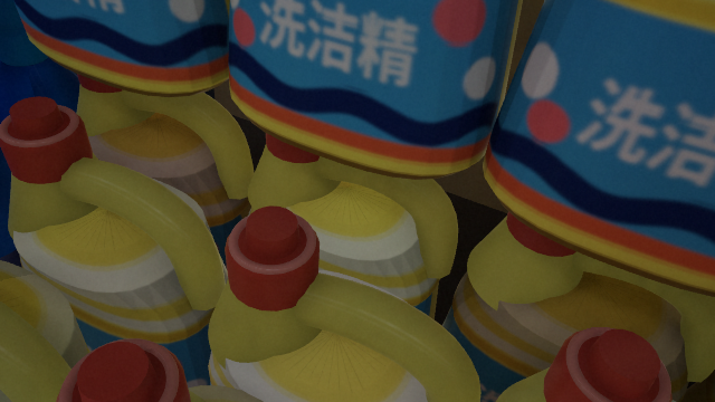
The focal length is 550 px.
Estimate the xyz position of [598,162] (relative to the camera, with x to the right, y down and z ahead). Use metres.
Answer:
(0.096, -0.015, 0.220)

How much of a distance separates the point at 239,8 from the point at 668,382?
24.2 cm

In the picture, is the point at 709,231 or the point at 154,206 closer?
the point at 709,231

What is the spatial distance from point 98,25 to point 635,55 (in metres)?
0.253

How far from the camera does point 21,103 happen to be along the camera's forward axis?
0.289 metres

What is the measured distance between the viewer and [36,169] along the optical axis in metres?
0.288

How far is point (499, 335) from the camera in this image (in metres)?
0.313

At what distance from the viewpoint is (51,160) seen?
11.32 inches

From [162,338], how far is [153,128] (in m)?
0.145

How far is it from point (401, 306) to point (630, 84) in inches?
4.90

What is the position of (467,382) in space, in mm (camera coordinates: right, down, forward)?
(47, 78, 237)

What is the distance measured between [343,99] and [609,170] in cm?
11.8

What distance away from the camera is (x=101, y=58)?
304 mm

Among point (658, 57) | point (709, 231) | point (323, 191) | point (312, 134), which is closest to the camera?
point (658, 57)

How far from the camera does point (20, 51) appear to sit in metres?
0.376

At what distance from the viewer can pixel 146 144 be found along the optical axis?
14.37 inches

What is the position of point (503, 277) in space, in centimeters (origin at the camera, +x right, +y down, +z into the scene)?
(7.9, 4.1, 30.0)

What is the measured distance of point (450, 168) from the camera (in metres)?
0.269

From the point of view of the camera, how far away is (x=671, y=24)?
184 millimetres

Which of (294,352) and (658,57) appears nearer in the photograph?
(658,57)

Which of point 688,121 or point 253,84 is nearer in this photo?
point 688,121

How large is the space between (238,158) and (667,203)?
0.249 m

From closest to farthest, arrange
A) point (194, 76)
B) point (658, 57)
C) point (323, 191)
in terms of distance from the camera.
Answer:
point (658, 57), point (194, 76), point (323, 191)
